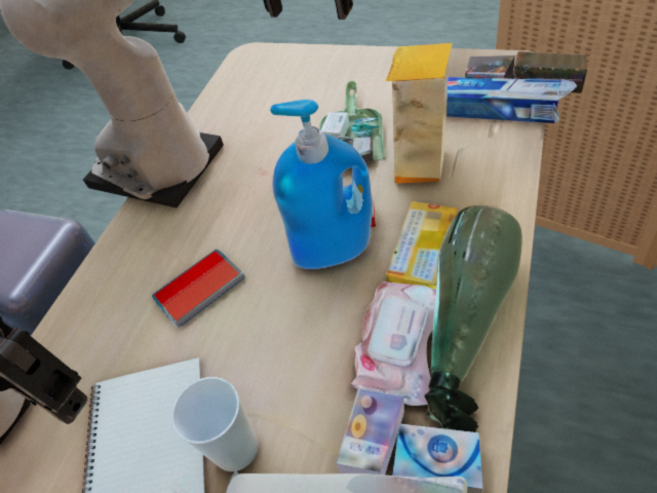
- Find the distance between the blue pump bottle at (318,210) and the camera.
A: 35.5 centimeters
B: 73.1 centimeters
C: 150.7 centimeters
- B
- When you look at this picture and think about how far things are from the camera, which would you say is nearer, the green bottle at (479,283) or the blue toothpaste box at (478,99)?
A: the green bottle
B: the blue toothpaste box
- A
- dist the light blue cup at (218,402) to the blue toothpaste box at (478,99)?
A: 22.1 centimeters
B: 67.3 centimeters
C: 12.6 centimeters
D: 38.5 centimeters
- B
